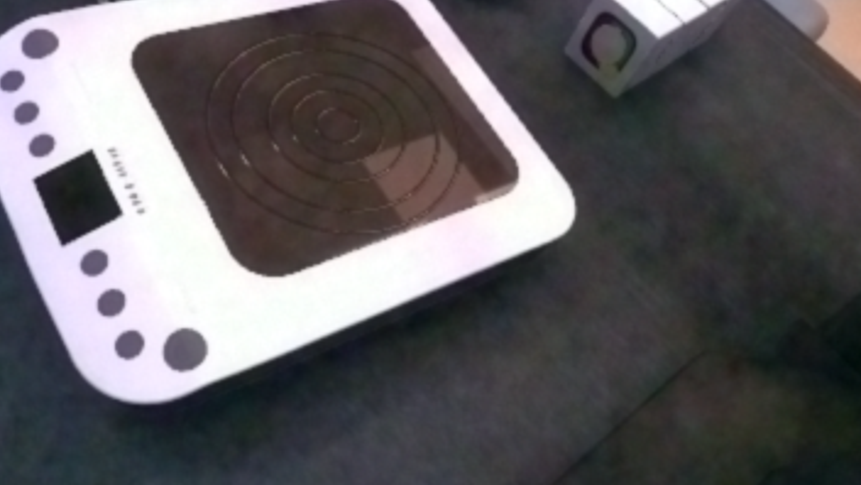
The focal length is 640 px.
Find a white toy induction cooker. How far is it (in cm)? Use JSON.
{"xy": [152, 192], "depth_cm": 20.2}
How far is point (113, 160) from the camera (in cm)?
20.4
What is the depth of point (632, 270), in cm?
27.3
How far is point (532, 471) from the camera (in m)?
0.22
